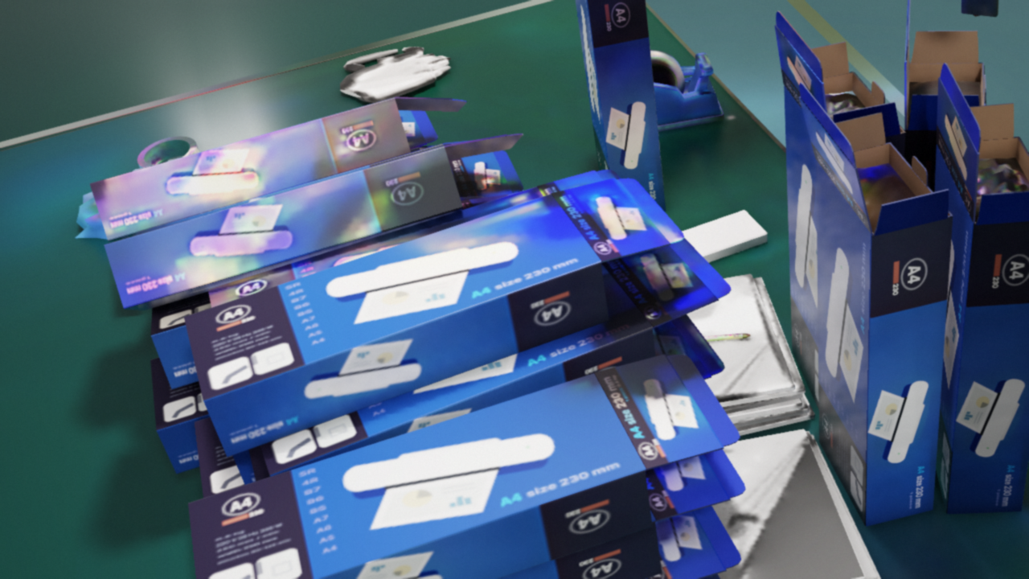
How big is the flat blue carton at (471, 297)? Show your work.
Physical size ≈ 44.2 cm
Endpoints: (200, 388), (678, 228)
Apparent size = √((678 - 200)² + (388 - 228)²) = 504 px
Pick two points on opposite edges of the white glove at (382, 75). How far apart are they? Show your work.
Physical size ≈ 19.8 cm
Endpoints: (340, 86), (450, 58)
Apparent size = √((450 - 340)² + (86 - 58)²) = 114 px
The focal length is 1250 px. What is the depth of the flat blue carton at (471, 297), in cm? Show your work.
Distance = focal length × physical size / apparent size = 1250 × 44.2 / 504 = 109.6 cm
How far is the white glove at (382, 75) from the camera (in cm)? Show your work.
Distance = focal length × physical size / apparent size = 1250 × 19.8 / 114 = 217.1 cm
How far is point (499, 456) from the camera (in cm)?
102.2
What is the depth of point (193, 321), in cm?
112.0
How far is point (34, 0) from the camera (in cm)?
273.4
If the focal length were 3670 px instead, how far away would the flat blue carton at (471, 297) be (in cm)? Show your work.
Distance = focal length × physical size / apparent size = 3670 × 44.2 / 504 = 321.9 cm
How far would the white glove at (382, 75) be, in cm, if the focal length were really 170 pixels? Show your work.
Distance = focal length × physical size / apparent size = 170 × 19.8 / 114 = 29.5 cm
